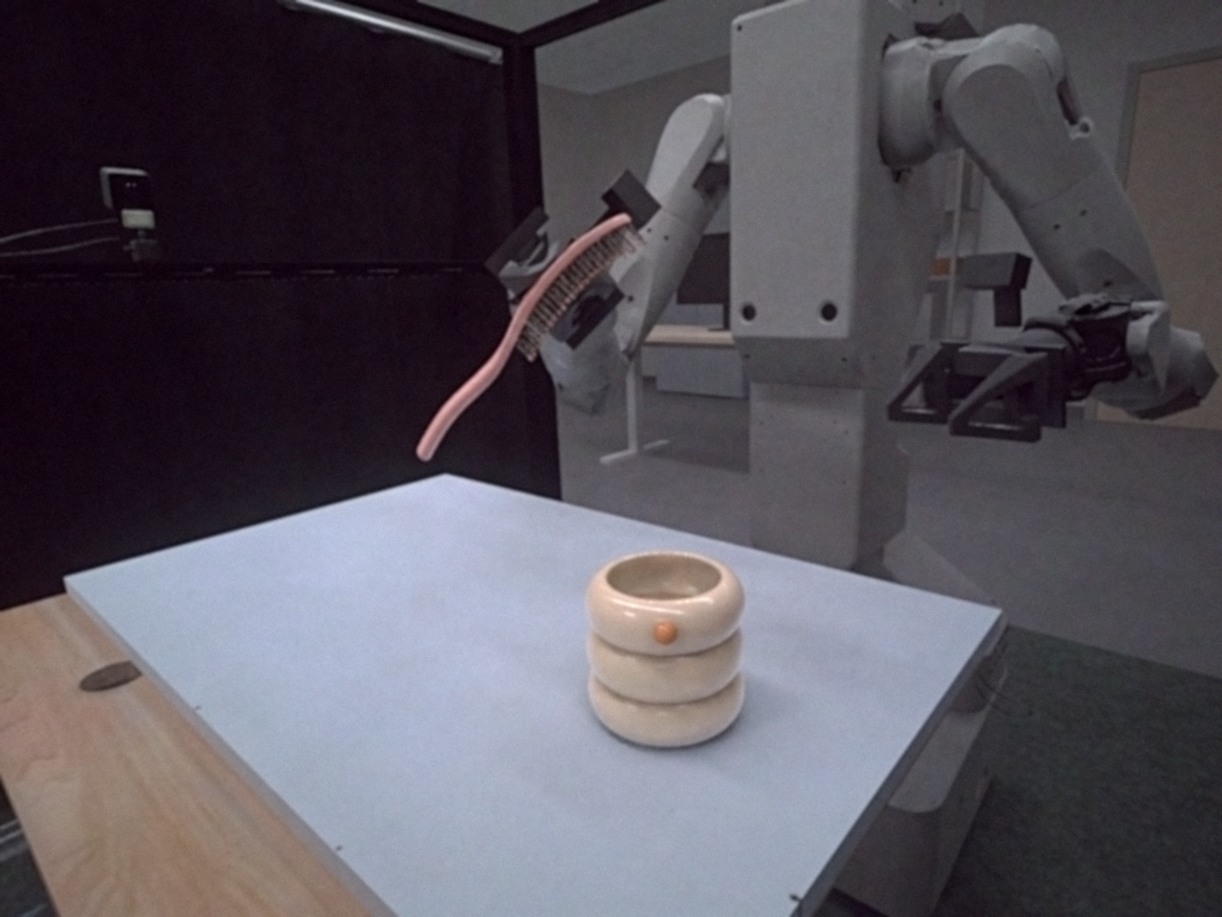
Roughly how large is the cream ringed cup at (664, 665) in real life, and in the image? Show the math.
Physical span ≈ 12.9 cm
Endpoints: (664, 551), (664, 746)
Span in pixels = 746 - 551 = 195 px
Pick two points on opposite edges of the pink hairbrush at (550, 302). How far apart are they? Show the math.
Physical span ≈ 19.7 cm
Endpoints: (431, 424), (629, 223)
Span in pixels = sqrt((629 - 431)^2 + (424 - 223)^2) = 282 px
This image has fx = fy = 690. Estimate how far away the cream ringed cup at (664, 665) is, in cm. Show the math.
Depth = focal length * physical span / span in pixels = 690 * 12.9 / 195 = 45.6 cm
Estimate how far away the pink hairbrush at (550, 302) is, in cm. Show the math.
Depth = focal length * physical span / span in pixels = 690 * 19.7 / 282 = 48.2 cm
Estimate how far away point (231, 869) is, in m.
0.379
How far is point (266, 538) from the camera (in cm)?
84.6
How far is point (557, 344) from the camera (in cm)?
74.7
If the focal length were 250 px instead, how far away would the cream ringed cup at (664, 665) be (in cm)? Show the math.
Depth = focal length * physical span / span in pixels = 250 * 12.9 / 195 = 16.5 cm
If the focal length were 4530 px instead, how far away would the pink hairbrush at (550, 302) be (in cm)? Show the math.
Depth = focal length * physical span / span in pixels = 4530 * 19.7 / 282 = 316.5 cm
